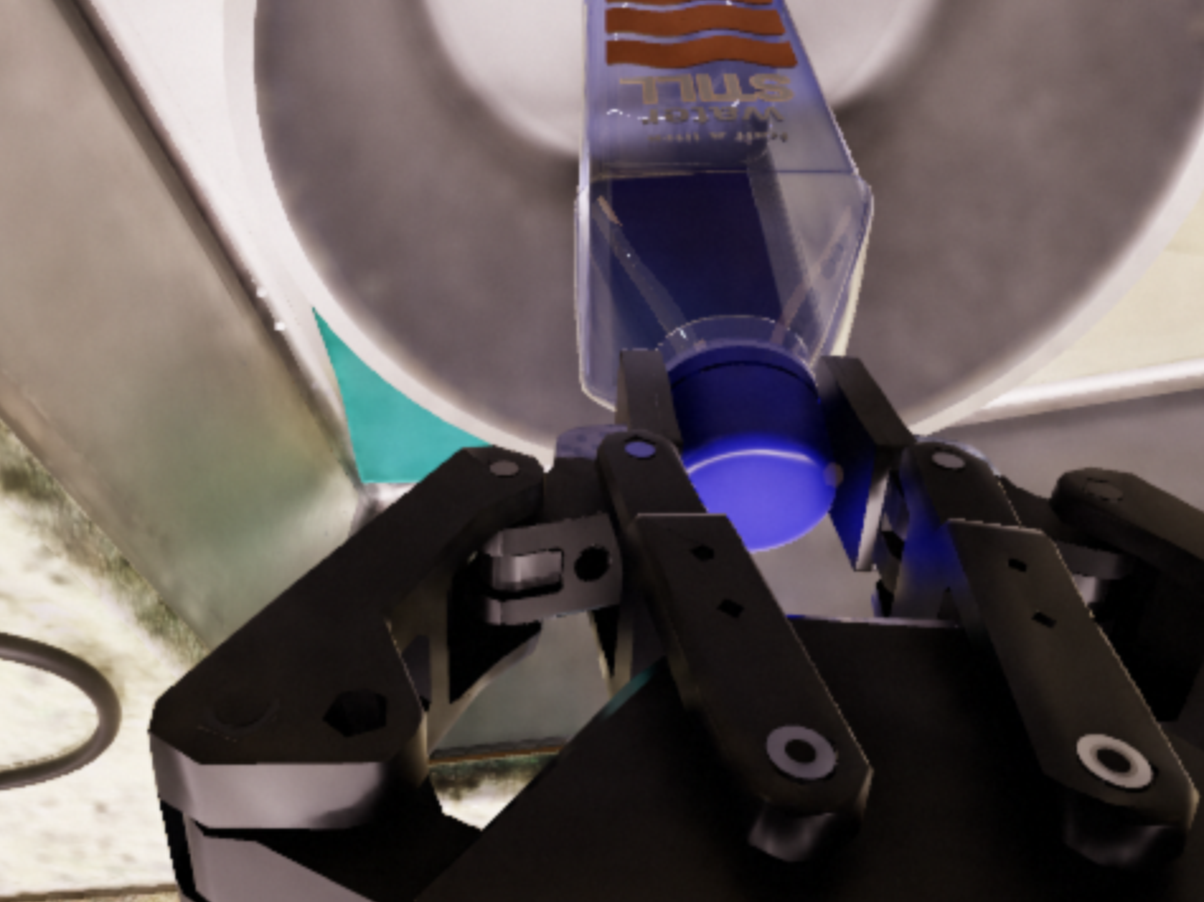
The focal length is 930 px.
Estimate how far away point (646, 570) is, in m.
0.10
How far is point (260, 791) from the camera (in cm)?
7.7
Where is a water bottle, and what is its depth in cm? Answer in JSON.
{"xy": [770, 209], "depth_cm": 17.5}
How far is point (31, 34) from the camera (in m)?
0.28
